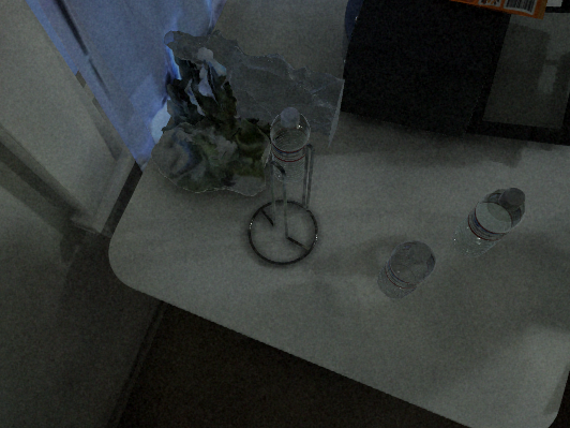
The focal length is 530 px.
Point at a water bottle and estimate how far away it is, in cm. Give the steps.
Position in the image: (482, 235)
Edges: (472, 208), (502, 238)
Apparent span = √((502 - 472)² + (238 - 208)²) = 42 px
Physical span ≈ 6.2 cm
Distance = focal length · physical span / apparent span = 530 · 6.2 / 42 = 78.2 cm
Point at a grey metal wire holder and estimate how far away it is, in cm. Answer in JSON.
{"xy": [268, 204], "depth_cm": 96.3}
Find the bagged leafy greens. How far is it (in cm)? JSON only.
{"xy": [214, 126], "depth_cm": 93.4}
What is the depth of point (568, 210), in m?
0.90
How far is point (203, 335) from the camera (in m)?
1.68
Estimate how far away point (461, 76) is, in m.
0.78
